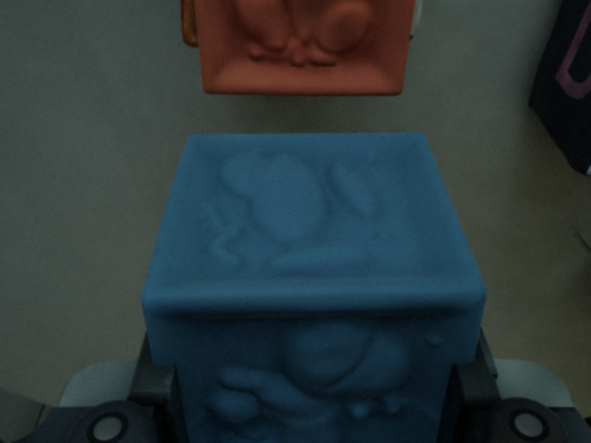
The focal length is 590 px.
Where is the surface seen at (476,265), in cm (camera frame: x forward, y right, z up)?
(9.5, 2.9, -0.7)

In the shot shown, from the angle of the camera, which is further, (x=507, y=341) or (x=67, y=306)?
(x=507, y=341)

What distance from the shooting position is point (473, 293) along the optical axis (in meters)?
0.090

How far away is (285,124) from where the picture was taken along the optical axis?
0.309 m

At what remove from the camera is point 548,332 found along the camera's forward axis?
41.2cm

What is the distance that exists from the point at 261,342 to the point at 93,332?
32.9 centimetres

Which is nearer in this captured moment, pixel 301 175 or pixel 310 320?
pixel 310 320

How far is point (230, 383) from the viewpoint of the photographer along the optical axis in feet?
0.339

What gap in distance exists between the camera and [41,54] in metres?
0.283

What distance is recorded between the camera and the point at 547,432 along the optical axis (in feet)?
0.279

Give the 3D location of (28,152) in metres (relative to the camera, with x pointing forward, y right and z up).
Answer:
(0.314, -0.143, 0.037)

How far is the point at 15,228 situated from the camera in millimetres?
343

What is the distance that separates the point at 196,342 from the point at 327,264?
0.084 feet

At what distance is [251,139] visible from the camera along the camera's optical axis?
0.432ft

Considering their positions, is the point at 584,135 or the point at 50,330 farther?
the point at 50,330

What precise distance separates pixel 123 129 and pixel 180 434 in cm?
23.3

